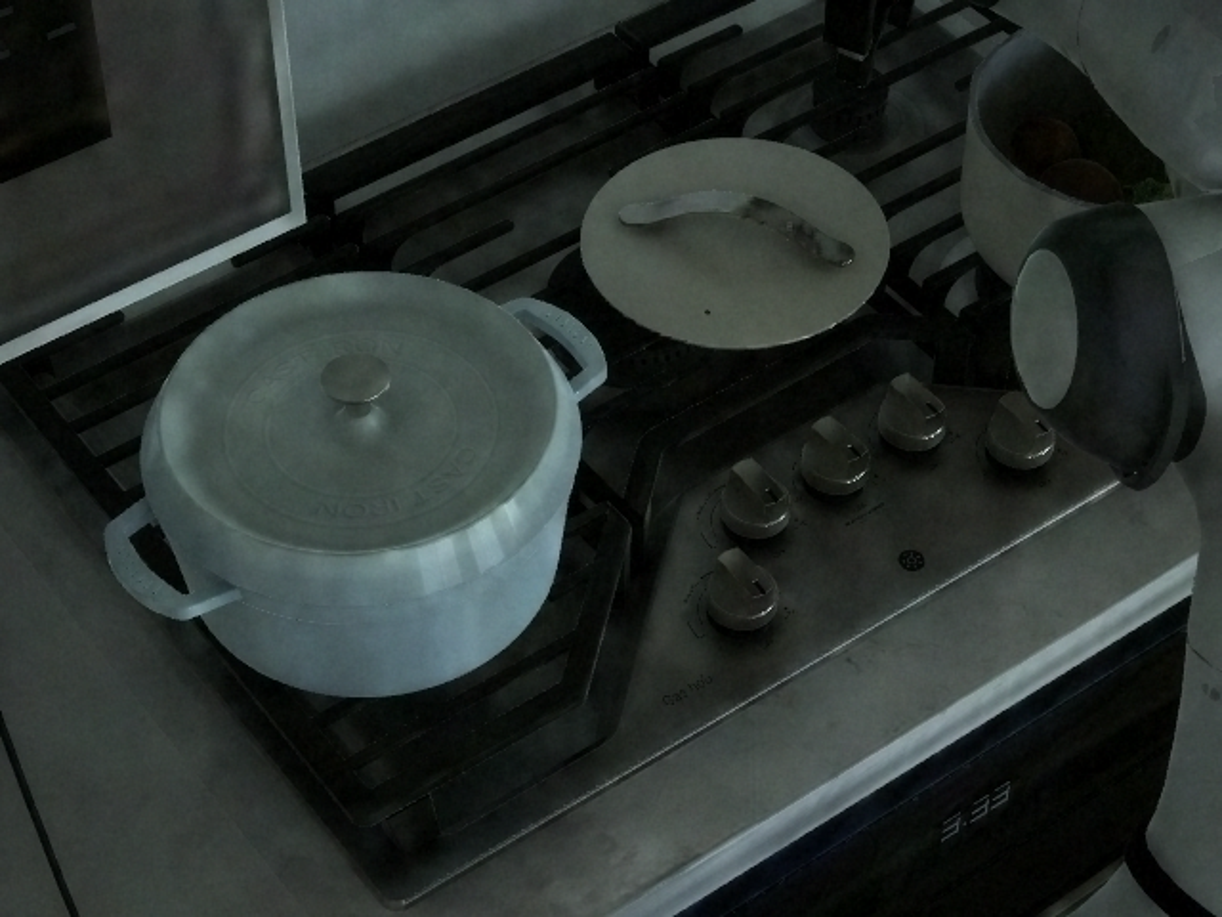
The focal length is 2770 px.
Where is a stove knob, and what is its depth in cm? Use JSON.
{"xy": [915, 428], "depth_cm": 170.3}
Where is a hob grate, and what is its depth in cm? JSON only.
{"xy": [604, 575], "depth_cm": 160.7}
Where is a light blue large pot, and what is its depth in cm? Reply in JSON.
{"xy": [291, 646], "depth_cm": 149.7}
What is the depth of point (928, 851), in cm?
172.1
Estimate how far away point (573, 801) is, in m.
1.546
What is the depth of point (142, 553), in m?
1.623
